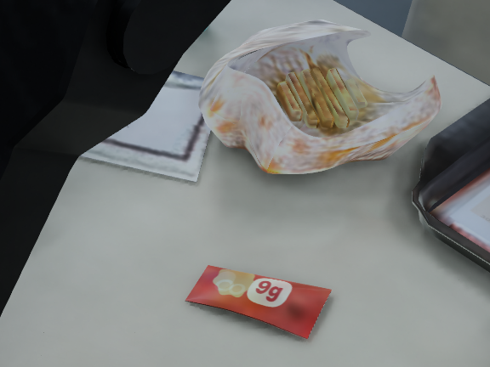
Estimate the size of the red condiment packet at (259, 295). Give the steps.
True span: about 8.3 cm
Endpoints: (199, 277), (319, 314)
Span in pixels = sqrt((319 - 199)^2 + (314 - 277)^2) = 126 px
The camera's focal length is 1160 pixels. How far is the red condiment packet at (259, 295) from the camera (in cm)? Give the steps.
Distance from the camera = focal length * true span / span in pixels = 1160 * 8.3 / 126 = 76.4 cm
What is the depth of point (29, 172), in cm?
40.1
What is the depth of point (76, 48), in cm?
36.6
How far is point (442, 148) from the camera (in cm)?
85.8
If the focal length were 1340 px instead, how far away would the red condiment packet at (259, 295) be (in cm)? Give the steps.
Distance from the camera = focal length * true span / span in pixels = 1340 * 8.3 / 126 = 88.3 cm
